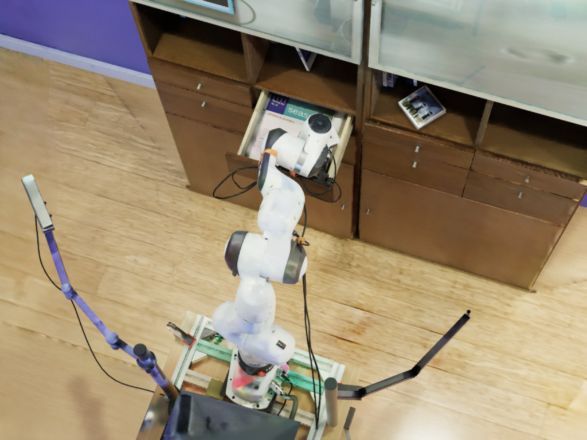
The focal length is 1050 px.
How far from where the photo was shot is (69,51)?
4.538m

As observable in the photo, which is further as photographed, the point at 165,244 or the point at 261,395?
the point at 165,244

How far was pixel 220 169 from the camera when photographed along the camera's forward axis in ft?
13.165

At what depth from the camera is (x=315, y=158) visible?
9.799 feet

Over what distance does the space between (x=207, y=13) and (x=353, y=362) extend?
1.670 meters

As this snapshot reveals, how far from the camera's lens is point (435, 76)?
2.861 m

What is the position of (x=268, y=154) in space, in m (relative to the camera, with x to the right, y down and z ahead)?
(-0.069, -0.181, 2.928)

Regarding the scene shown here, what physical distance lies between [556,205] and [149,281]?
169.8 cm

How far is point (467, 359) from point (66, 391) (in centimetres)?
156.1

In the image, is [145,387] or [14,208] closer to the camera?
[145,387]

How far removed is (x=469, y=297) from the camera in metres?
4.160

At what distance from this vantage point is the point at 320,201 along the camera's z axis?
155.66 inches

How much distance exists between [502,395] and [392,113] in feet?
4.430

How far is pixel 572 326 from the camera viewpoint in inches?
161.49

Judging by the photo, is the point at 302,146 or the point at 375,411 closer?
the point at 302,146

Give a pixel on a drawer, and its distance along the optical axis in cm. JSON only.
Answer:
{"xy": [238, 160], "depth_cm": 323.8}

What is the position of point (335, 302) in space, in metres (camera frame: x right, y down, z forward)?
(0.167, 0.326, 4.176)

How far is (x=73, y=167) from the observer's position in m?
4.432
